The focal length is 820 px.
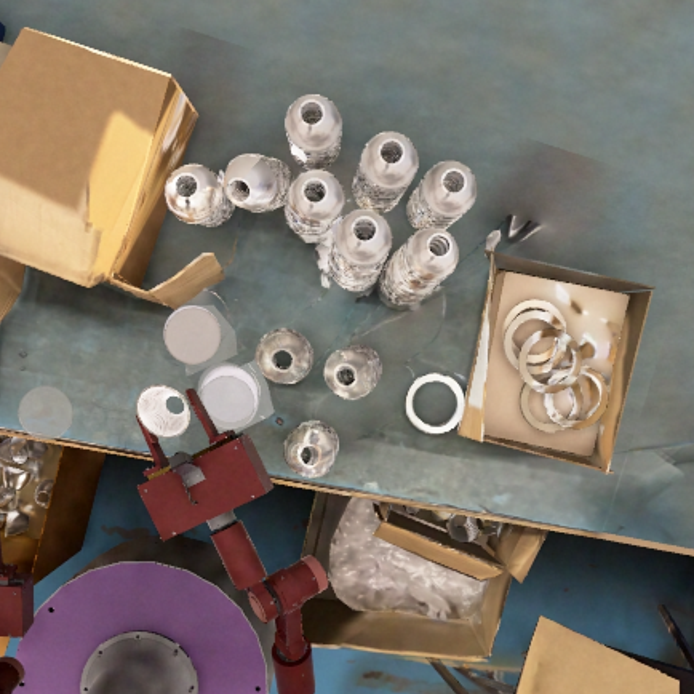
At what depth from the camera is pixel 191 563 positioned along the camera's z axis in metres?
1.831

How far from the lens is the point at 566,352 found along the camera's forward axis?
121.0 cm

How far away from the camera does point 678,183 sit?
1.287 meters

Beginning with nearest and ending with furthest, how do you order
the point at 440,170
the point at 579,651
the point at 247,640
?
1. the point at 440,170
2. the point at 579,651
3. the point at 247,640

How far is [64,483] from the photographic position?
1.822 m

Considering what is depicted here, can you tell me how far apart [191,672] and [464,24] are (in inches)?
55.05

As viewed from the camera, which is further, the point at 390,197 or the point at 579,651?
the point at 579,651

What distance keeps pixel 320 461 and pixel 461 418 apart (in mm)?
250

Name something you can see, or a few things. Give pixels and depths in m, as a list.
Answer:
- brown box (75, 133): 1.103 m

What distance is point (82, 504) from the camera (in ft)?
6.554

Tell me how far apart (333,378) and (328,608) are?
105.4cm

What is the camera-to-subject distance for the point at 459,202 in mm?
1097

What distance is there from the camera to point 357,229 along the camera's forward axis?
3.570ft

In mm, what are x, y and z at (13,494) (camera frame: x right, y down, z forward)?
(-839, 375, 2090)

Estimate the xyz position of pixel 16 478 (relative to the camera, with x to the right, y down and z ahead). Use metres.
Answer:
(-0.811, 0.327, 2.041)

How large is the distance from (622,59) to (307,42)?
48.9 cm

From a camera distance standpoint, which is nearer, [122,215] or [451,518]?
[122,215]

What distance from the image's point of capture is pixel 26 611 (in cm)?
121.2
